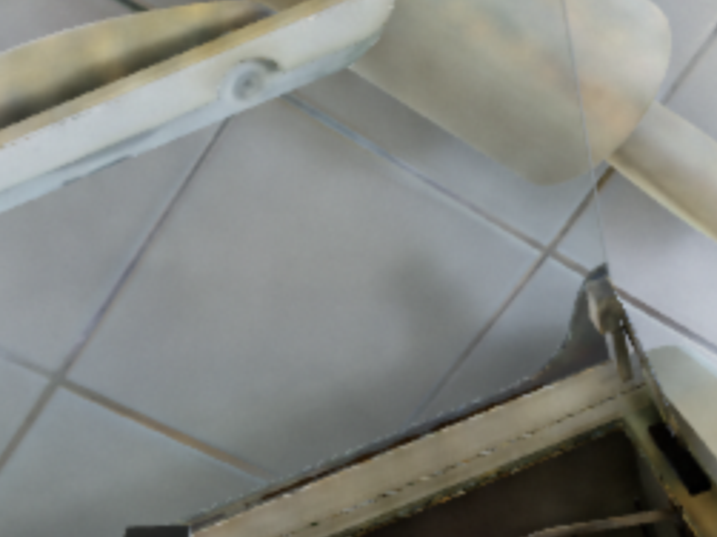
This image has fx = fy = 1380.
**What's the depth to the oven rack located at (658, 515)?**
39.6 centimeters.

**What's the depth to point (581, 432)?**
42.9 centimeters.

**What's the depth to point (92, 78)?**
31.4 centimeters.

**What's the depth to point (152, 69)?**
30.3 centimeters.

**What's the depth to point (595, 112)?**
35.7 centimeters.

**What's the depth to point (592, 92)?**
35.4 centimeters.

